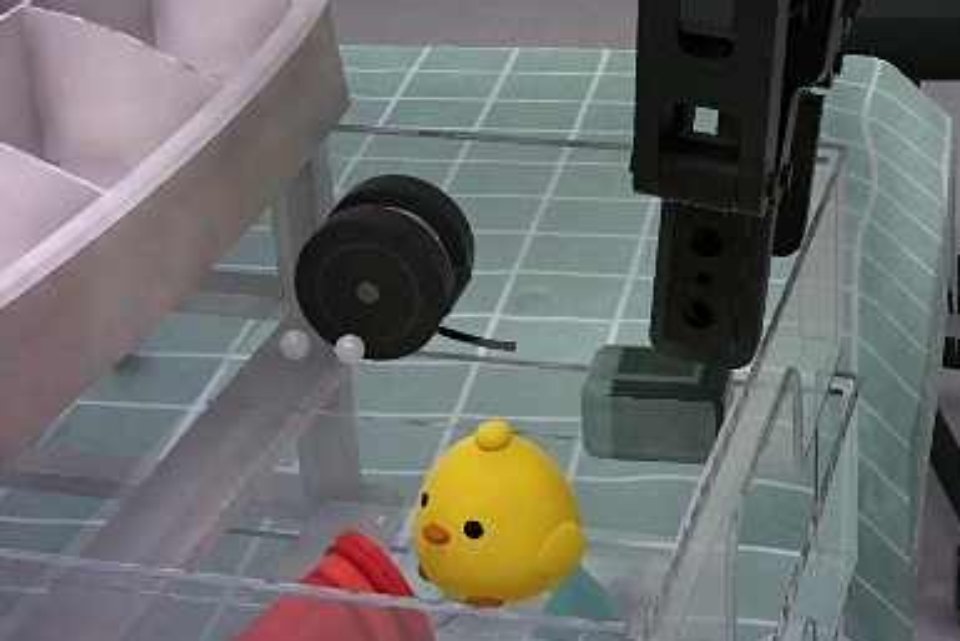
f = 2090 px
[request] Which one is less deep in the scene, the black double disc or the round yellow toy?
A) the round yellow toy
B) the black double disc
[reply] A)
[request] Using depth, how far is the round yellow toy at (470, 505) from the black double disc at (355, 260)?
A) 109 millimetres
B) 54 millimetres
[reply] A)
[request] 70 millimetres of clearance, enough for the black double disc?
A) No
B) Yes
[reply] B)
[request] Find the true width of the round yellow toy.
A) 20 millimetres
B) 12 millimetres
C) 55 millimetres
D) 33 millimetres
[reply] D)
